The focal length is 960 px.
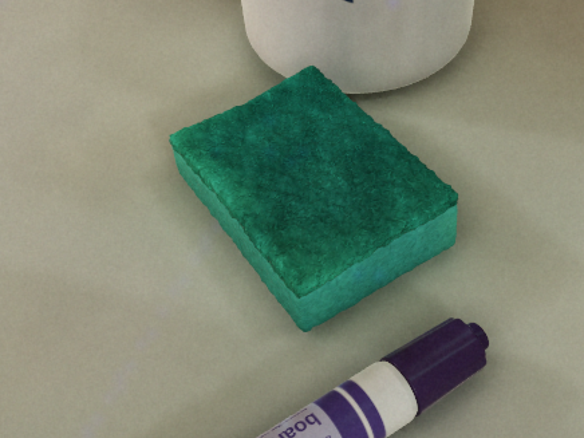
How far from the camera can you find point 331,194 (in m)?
0.29

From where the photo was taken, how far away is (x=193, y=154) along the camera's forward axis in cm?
30.7

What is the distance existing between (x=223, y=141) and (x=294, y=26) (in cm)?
5.2

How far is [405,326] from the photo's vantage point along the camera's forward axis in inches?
11.10

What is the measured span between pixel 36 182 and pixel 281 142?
0.09 metres

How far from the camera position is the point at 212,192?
30.2 centimetres

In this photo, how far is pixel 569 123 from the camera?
33.4 cm

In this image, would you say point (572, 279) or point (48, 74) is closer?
point (572, 279)

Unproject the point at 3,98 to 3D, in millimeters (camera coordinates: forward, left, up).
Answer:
(361, 108, 45)

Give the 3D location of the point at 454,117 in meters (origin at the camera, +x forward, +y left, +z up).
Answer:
(0.340, -0.058, 0.036)

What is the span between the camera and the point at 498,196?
0.31 meters

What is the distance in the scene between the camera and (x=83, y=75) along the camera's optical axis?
36.7 cm

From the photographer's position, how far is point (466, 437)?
25.7 centimetres

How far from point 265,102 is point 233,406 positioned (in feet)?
0.35

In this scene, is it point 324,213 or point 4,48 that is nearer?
point 324,213

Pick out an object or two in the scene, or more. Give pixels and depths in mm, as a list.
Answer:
- green sponge (320, 206): 285 mm

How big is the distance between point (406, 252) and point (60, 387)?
107mm

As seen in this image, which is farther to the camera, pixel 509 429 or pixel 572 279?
pixel 572 279
